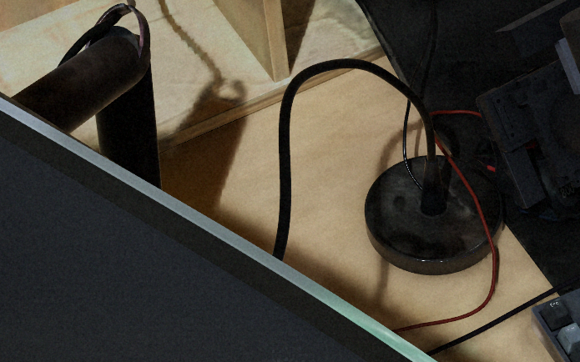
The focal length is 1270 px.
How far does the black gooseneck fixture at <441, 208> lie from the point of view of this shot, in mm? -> ~1101 mm
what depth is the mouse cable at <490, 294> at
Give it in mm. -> ~1065 mm
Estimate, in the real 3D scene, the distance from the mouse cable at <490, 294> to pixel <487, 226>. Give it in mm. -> ~61 mm
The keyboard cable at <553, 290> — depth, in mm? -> ~1062 mm
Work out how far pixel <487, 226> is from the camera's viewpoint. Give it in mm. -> ~1091 mm
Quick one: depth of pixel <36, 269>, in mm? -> ~553 mm
